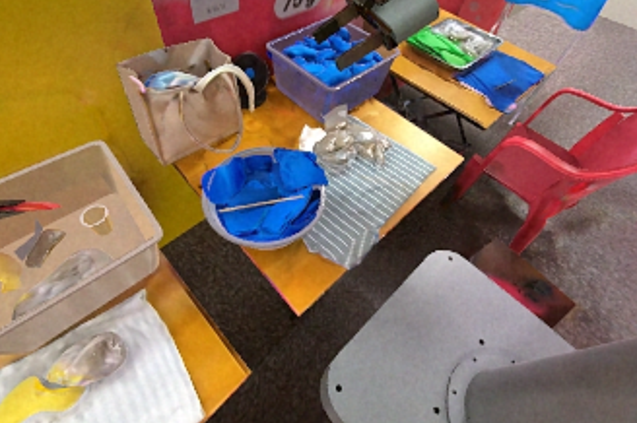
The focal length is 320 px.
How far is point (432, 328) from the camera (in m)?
0.743
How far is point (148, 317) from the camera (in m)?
0.597
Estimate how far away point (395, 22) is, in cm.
53.3
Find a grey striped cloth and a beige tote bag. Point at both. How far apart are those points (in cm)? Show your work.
Grey striped cloth: pixel (338, 231), depth ≈ 68.6 cm
Beige tote bag: pixel (193, 109), depth ≈ 67.9 cm
Gap across the image ≈ 40.5 cm
Depth gap = 68.6 − 67.9 = 0.7 cm
Straight-line distance = √(gap across the image² + depth gap²) = √(40.5² + 0.7²) = 40.5 cm
